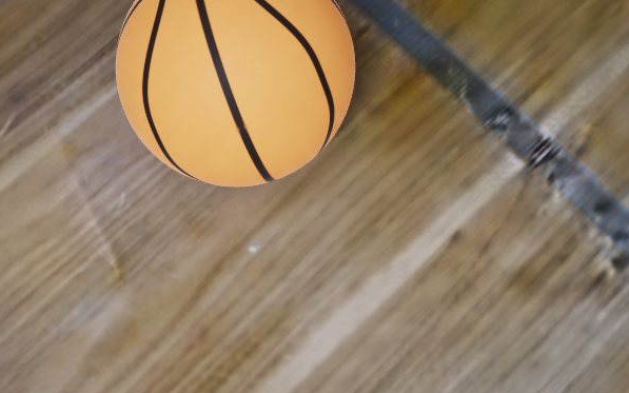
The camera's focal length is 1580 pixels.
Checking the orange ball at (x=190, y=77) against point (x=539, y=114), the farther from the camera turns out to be point (x=539, y=114).
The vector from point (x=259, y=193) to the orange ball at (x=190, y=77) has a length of 4.4 in.
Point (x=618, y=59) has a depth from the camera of 33.1 in.
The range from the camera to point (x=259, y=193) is 31.8 in.
